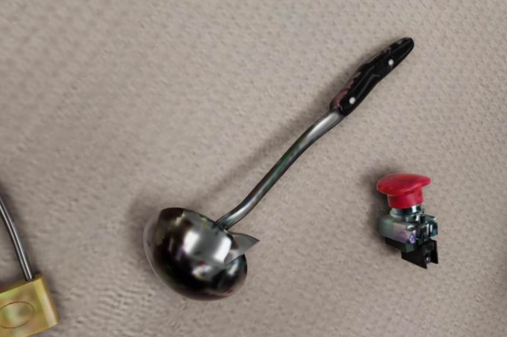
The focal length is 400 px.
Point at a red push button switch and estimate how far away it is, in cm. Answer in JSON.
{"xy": [416, 234], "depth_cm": 30.5}
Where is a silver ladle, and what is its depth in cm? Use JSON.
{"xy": [208, 248], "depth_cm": 23.5}
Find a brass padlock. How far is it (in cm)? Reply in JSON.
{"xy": [22, 302], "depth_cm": 23.1}
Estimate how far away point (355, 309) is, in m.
0.33
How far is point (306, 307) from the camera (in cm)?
31.7
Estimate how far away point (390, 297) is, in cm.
34.5
